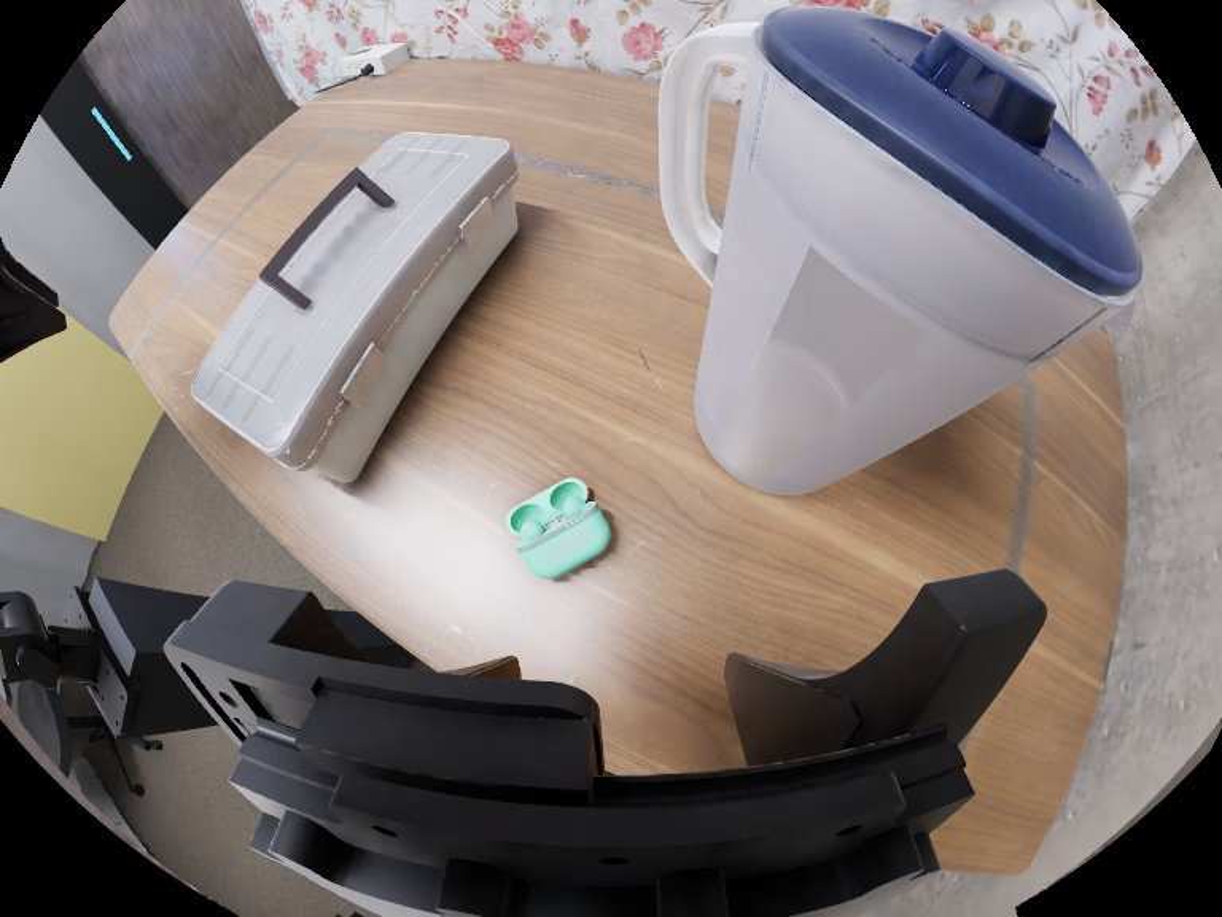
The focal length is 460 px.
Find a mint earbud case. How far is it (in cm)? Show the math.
Location: (559, 542)
Edge pixels: (518, 552), (599, 507)
Size in the image = sqrt((599 - 518)^2 + (552 - 507)^2) = 93 px
True size: about 5.9 cm
Depth = focal length * true size / size in the image = 460 * 5.9 / 93 = 29.2 cm
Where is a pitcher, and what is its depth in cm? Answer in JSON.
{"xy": [790, 373], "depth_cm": 17.6}
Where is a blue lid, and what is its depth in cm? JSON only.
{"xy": [985, 104], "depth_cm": 7.3}
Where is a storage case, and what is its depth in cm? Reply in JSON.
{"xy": [387, 280], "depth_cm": 26.5}
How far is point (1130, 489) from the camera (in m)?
0.302
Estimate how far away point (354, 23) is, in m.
0.516
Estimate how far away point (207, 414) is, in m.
0.349
